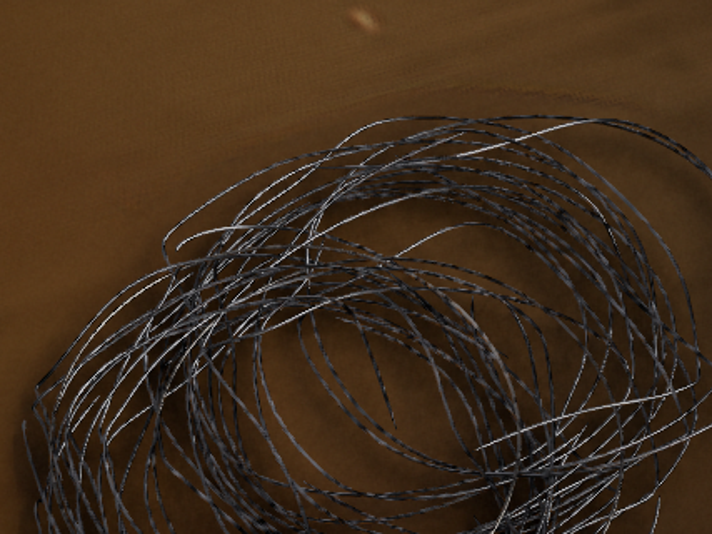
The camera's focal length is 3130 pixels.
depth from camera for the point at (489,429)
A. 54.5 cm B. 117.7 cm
A.

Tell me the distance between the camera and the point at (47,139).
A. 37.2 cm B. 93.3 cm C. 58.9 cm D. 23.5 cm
C.

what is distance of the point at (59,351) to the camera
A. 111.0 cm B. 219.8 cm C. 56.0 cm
C.

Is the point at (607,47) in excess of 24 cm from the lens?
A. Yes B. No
A.

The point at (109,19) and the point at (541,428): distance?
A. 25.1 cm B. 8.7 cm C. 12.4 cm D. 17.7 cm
C.

